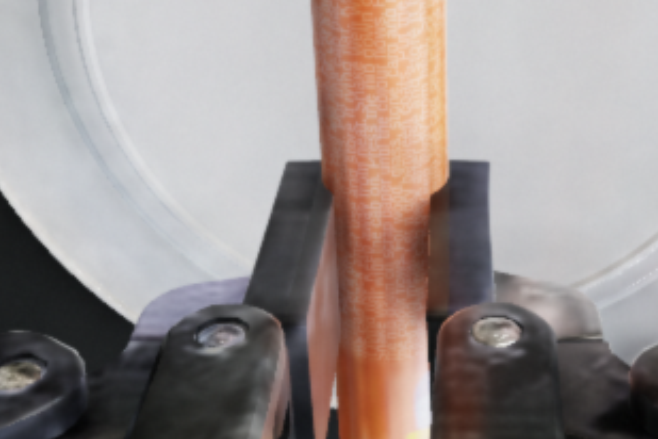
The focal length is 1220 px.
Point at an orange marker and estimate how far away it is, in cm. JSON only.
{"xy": [382, 199], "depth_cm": 14.8}
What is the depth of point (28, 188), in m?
0.24
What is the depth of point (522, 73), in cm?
22.3
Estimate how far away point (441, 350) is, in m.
0.12
